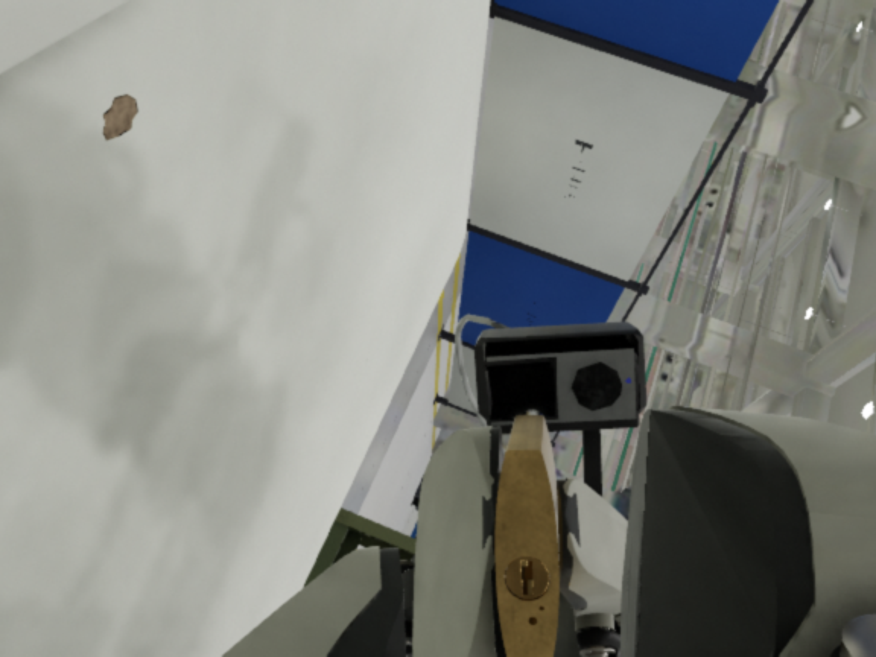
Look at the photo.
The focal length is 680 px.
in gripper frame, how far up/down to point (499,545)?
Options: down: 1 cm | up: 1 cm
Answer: down: 1 cm
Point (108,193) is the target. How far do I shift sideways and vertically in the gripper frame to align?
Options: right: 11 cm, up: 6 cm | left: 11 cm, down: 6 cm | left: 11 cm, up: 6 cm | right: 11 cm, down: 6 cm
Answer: left: 11 cm, up: 6 cm
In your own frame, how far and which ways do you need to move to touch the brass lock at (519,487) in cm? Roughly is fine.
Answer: Right: 0 cm, up: 0 cm, forward: 4 cm.
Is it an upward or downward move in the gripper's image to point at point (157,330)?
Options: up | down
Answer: up
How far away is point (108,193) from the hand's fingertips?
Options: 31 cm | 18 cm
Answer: 18 cm
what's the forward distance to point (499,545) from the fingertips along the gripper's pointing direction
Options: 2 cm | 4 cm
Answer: 4 cm
